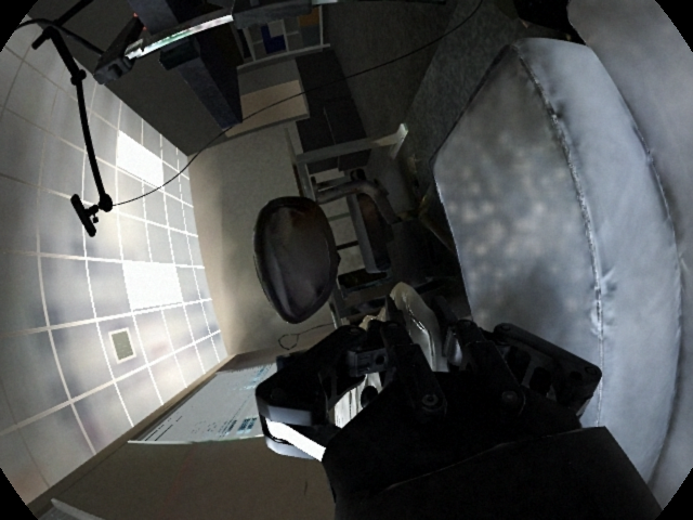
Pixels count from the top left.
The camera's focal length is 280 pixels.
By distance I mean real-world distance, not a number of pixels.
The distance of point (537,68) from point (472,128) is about 10 cm.
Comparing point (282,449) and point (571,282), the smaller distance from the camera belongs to point (282,449).
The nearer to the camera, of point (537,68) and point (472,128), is point (537,68).
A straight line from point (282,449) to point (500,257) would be 25 cm long.
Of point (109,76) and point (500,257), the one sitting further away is point (500,257).
